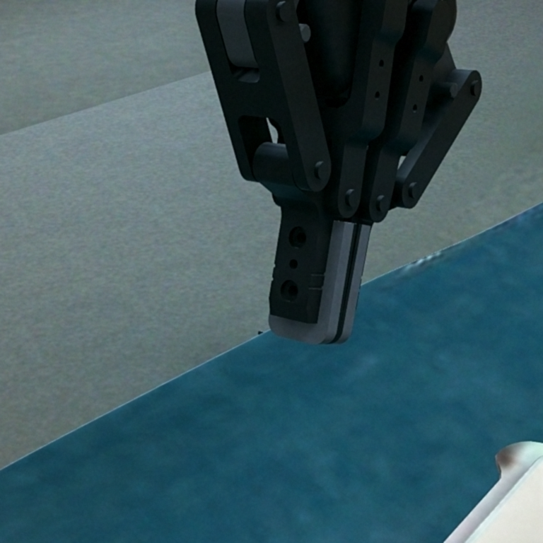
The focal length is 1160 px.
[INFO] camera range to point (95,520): 42.1cm.
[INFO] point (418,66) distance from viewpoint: 34.7cm.
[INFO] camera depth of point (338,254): 34.1cm.
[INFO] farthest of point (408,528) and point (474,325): Point (474,325).
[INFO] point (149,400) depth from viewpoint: 48.1cm.
